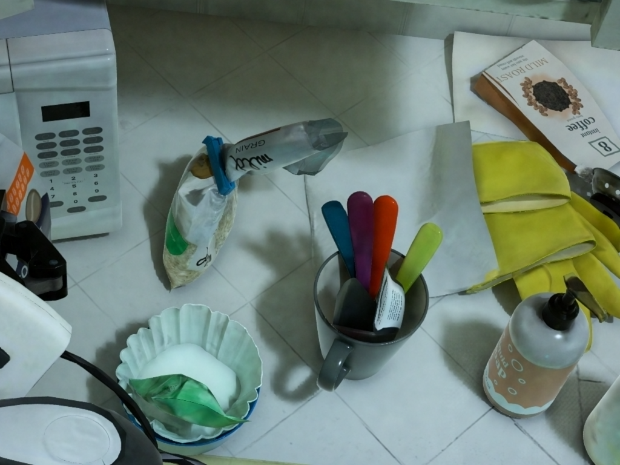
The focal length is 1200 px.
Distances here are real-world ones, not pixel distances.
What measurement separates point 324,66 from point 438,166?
17.6 cm

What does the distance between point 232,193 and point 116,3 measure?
1.031 ft

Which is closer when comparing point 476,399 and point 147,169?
point 476,399

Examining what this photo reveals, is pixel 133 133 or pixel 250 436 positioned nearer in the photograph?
pixel 250 436

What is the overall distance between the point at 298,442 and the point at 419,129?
14.71 inches

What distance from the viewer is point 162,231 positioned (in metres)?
1.14

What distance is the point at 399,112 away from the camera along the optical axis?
4.095 feet

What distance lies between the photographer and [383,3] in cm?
126.9

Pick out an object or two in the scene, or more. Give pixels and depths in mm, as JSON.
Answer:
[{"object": "green packet", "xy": [184, 402], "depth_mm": 936}, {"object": "plastic bag", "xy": [191, 224], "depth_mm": 1069}, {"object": "white printed paper package", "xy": [545, 97], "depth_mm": 1248}, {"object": "green spoon", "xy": [418, 254], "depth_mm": 1012}, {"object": "soap bottle", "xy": [527, 342], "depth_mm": 975}]

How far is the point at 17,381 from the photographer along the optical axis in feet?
2.16

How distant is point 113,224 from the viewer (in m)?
1.09

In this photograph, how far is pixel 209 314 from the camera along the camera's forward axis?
40.13 inches

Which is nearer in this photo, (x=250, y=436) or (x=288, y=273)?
(x=250, y=436)

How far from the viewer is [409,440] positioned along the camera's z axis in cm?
104.5

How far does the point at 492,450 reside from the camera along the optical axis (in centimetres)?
104.8

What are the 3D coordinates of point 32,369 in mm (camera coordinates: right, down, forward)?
(-152, 75, 657)

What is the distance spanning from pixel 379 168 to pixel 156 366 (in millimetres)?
316

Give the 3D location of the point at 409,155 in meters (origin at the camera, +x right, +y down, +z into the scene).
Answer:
(0.101, -0.078, 1.213)
